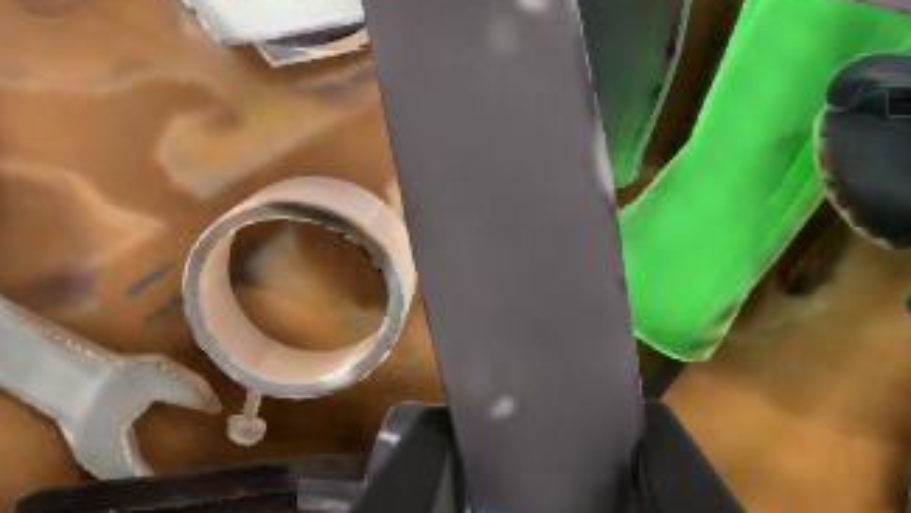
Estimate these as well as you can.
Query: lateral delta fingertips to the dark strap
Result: Left: 3.8 centimetres.
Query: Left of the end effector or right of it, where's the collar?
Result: Left.
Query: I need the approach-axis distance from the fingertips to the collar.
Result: Approx. 5.8 centimetres.
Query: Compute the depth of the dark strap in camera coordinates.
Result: Approx. 17.5 centimetres.
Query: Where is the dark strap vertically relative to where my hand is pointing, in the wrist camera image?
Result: Down: 5.1 centimetres.
